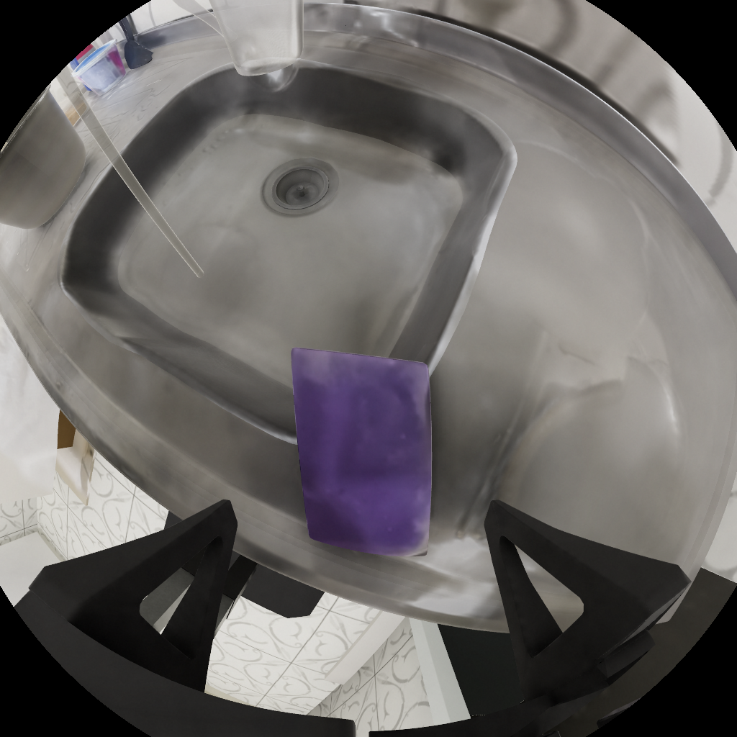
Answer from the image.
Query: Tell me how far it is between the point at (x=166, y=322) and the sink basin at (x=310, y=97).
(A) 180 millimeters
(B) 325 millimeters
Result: B
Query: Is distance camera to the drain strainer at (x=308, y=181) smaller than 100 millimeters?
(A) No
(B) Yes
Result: A
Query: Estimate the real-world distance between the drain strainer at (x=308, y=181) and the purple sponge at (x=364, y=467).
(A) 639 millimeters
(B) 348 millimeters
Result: B
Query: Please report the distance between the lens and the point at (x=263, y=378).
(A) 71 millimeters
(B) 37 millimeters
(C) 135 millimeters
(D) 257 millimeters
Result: D
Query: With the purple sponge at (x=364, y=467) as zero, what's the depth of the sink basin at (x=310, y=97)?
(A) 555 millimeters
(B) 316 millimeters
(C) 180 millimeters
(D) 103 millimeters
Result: D
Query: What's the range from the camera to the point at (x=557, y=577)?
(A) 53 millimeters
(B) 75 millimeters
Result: A
